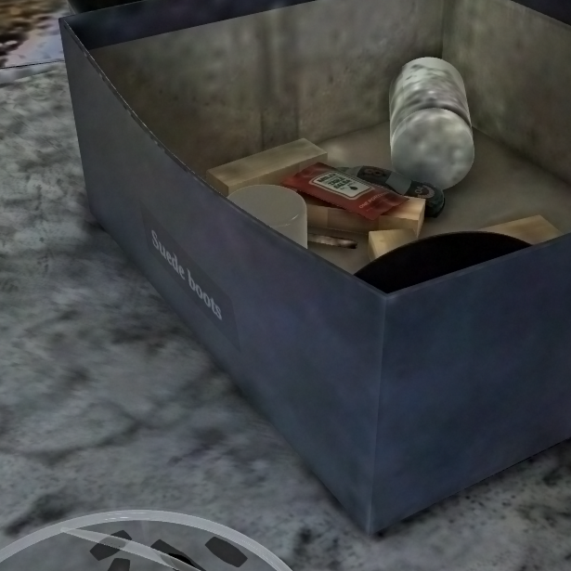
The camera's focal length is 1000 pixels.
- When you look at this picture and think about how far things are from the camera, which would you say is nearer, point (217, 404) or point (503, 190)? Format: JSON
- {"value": "point (217, 404)"}
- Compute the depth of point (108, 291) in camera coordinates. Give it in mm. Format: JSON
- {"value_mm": 538}
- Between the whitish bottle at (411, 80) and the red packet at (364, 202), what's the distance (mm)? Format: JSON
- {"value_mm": 119}
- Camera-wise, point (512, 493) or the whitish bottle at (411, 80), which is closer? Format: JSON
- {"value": "point (512, 493)"}
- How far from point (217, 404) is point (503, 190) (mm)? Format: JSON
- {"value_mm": 252}
